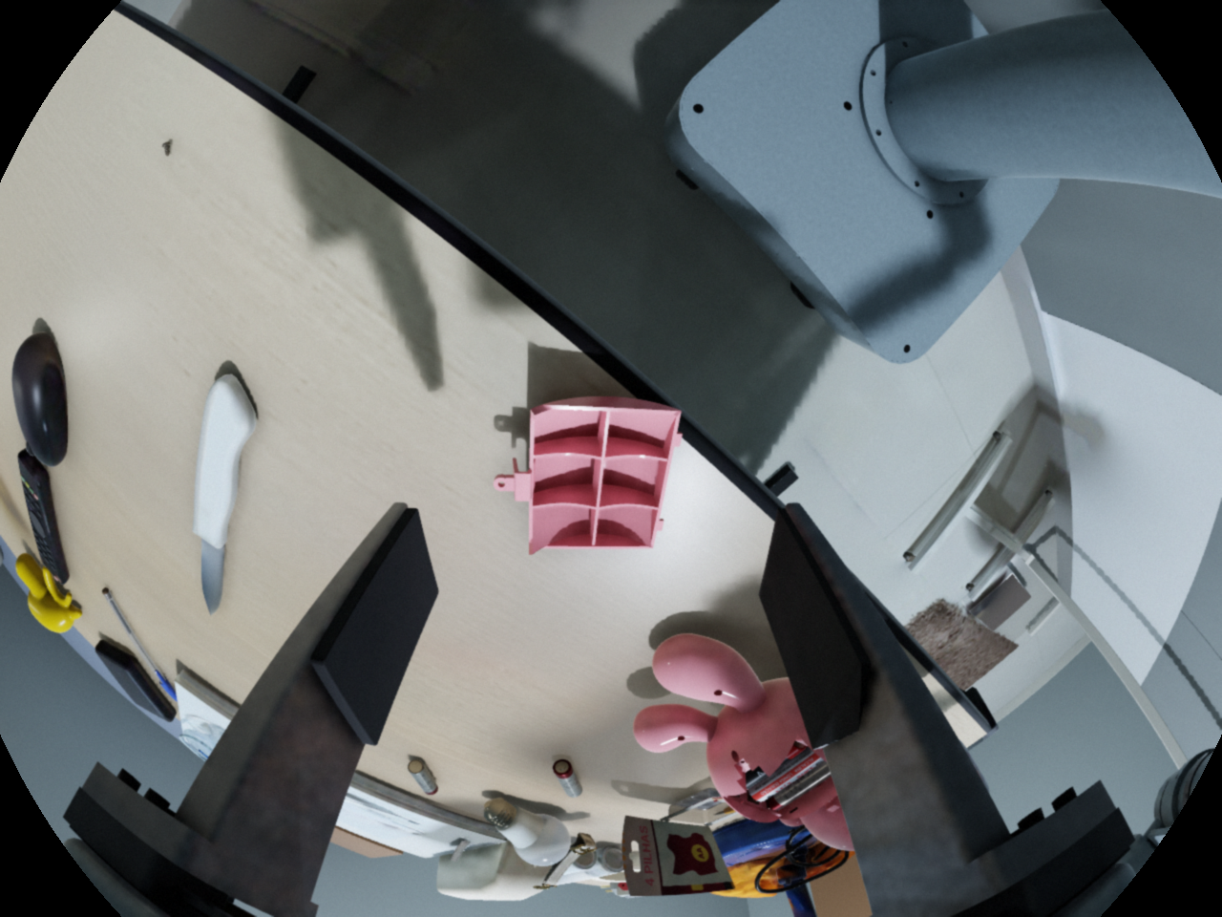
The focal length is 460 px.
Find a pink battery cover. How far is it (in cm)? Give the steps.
Location: (567, 490)
Endpoints: (494, 479), (670, 469)
Apparent size = sqrt((670 - 494)^2 + (479 - 469)^2) = 176 px
Real size: about 5.9 cm
Distance = focal length * real size / apparent size = 460 * 5.9 / 176 = 15.4 cm
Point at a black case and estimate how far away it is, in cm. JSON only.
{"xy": [146, 699], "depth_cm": 27.8}
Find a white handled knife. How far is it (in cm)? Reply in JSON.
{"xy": [215, 444], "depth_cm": 15.1}
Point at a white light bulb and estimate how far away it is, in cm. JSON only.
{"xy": [551, 834], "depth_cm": 31.6}
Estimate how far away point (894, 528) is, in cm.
115.9
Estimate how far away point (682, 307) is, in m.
0.876
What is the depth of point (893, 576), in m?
1.252
